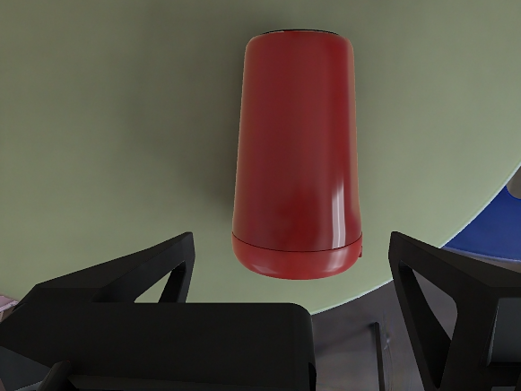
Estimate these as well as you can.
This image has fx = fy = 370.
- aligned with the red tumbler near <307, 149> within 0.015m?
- nope
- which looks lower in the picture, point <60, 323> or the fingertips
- point <60, 323>
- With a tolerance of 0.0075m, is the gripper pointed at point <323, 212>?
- nope
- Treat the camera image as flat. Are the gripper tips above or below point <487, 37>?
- below
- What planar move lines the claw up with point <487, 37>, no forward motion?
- right by 0.155m and up by 0.081m
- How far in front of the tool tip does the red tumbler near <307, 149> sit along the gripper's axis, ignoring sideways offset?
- 0.047m
